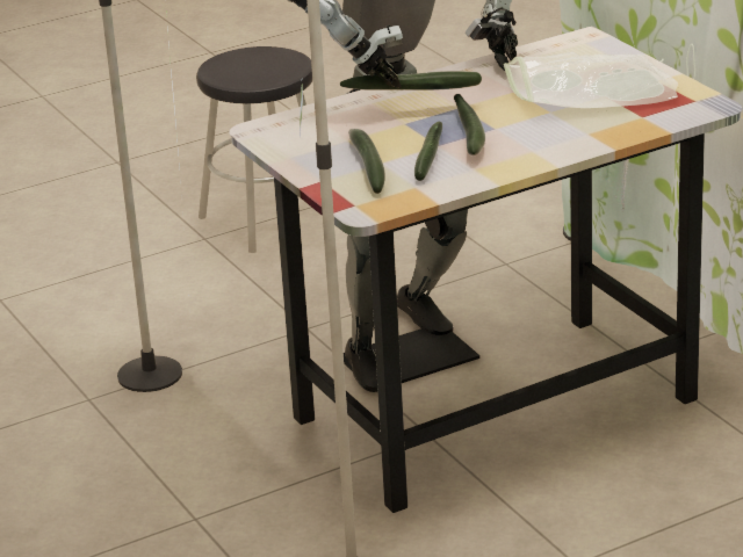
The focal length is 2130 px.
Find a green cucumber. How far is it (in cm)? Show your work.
Position in the image: (441, 82)
Opposite edges: (341, 86), (481, 78)
Apparent size = √((481 − 341)² + (86 − 78)²) = 140 px
Physical size ≈ 30.9 cm
Distance = focal length × physical size ÷ apparent size = 2130 × 30.9 ÷ 140 = 470.1 cm
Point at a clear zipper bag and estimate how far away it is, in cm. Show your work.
Position in the image: (619, 77)
Opposite edges: (507, 79), (674, 79)
Apparent size = 674 − 507 = 167 px
Physical size ≈ 37.4 cm
Distance = focal length × physical size ÷ apparent size = 2130 × 37.4 ÷ 167 = 477.0 cm
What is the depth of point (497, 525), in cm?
460.7
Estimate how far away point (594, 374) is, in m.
4.815
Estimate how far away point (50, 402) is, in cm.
515.1
